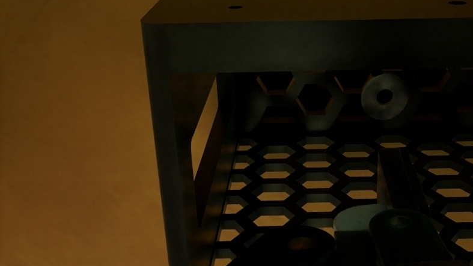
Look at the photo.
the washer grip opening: 0.019 m.
